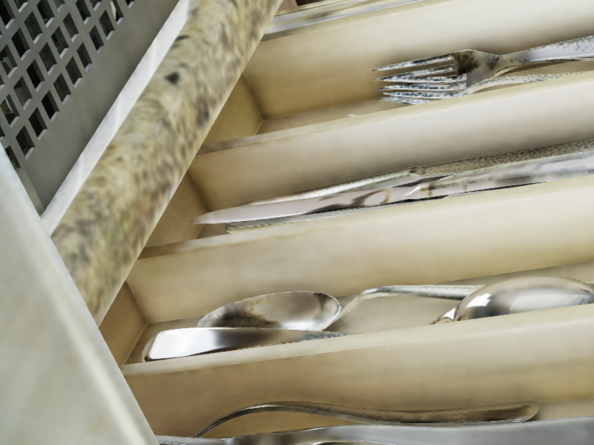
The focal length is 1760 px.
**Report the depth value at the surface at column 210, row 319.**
0.806 meters

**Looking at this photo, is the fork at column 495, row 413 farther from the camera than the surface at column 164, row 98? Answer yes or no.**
No

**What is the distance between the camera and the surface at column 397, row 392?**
0.696 meters

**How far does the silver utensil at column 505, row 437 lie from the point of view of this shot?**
0.646 meters

